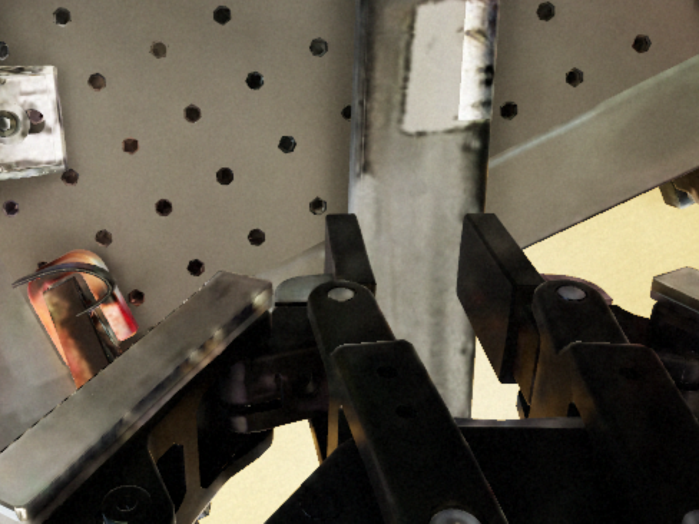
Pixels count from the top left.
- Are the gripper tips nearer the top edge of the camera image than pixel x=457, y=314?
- Yep
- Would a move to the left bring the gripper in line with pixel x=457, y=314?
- Nope
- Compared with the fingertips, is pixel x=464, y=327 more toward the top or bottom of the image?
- Bottom
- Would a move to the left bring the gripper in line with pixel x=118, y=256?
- Yep
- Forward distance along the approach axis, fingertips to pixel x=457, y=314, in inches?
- About 2.1 in
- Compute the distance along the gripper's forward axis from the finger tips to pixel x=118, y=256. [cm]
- About 8.5 cm
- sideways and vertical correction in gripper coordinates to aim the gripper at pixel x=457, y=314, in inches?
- 1.2 in right, 1.9 in down
